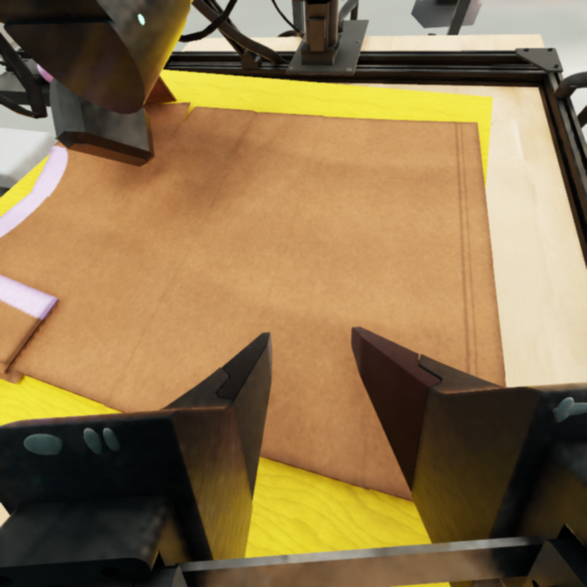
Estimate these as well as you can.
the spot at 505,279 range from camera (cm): 26
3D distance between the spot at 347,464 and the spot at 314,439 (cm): 2
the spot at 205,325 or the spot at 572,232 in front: spot at 205,325
